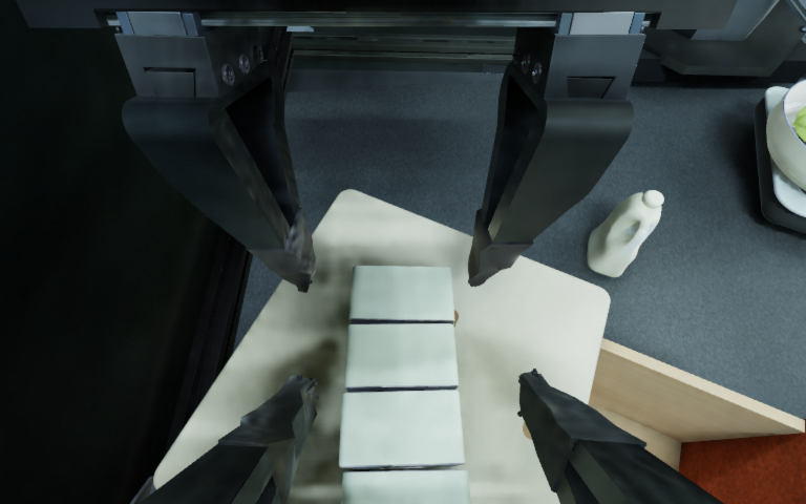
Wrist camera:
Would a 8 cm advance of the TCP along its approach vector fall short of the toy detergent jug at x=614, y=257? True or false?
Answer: true
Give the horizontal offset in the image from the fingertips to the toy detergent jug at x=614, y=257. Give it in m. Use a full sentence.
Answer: The lateral shift required before the jaws line up with the toy detergent jug at x=614, y=257 is 0.147 m to the right.
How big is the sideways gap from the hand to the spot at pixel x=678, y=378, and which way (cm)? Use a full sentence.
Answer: Centering the tool tip on the spot at pixel x=678, y=378 calls for a sideways translation of 12.0 cm to the right.
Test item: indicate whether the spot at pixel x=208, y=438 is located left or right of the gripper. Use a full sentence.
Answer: Relative to my fingers, the spot at pixel x=208, y=438 is on my left.
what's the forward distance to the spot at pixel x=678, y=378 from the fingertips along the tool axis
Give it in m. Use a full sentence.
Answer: The axial distance from the jaws to the spot at pixel x=678, y=378 is 0.038 m.
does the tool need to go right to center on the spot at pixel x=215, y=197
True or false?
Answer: false
